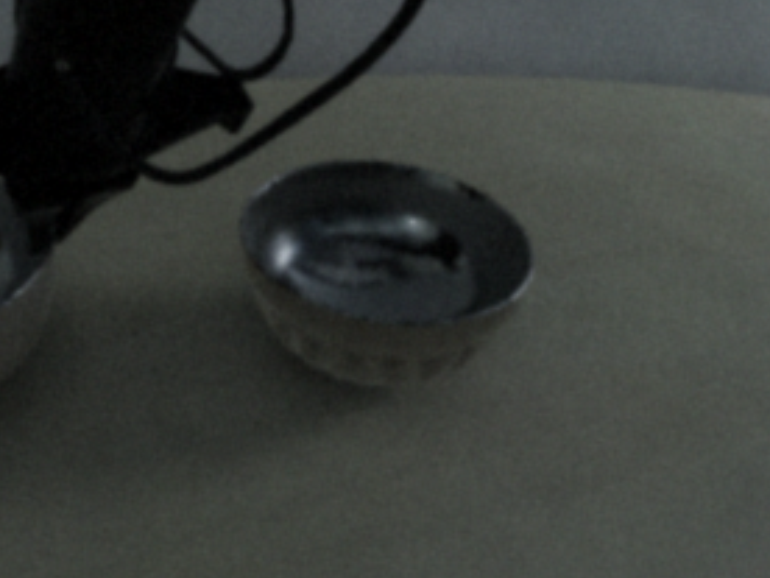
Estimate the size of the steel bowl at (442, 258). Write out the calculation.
Actual size ≈ 13.1 cm
Edge pixels: (245, 273), (532, 273)
Apparent size = 532 - 245 = 287 px
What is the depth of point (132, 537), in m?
0.268
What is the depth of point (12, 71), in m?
0.219
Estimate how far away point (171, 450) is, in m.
0.302
